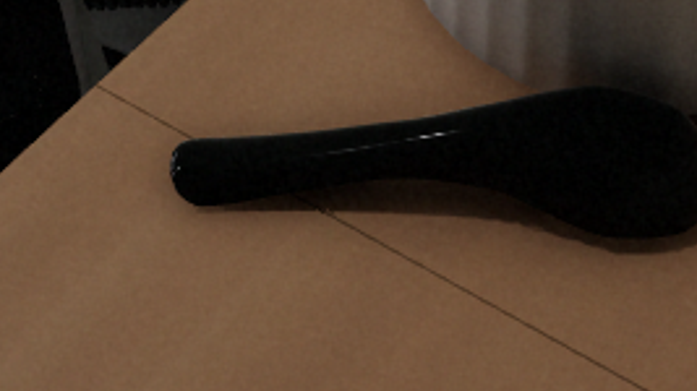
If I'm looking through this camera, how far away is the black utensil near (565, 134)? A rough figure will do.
About 27 inches
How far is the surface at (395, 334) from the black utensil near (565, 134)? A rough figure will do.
About 3 inches
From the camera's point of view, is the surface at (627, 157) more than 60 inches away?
No
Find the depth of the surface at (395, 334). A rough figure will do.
About 27 inches
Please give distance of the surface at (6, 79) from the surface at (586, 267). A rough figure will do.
About 14 inches
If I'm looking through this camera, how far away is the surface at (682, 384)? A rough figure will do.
About 27 inches
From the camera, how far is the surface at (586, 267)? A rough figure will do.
About 28 inches
